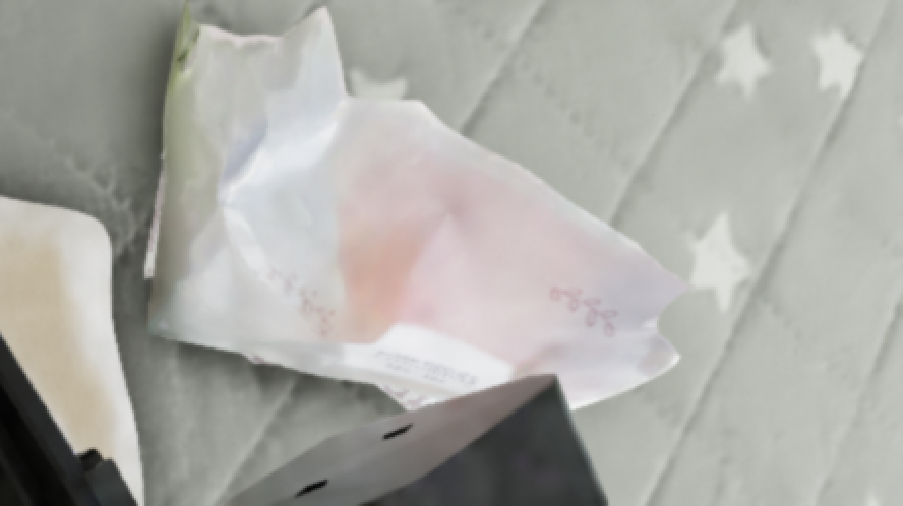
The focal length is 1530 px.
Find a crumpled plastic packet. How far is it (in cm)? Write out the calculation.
Location: (271, 141)
Edges: (162, 149), (673, 299)
Size in pixels = √((673 − 162)² + (299 − 149)²) = 533 px
Physical size ≈ 11.8 cm
Distance from the camera = focal length × physical size ÷ size in pixels = 1530 × 11.8 ÷ 533 = 33.9 cm
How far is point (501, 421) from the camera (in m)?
0.194
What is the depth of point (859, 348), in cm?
47.3
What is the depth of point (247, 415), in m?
0.348
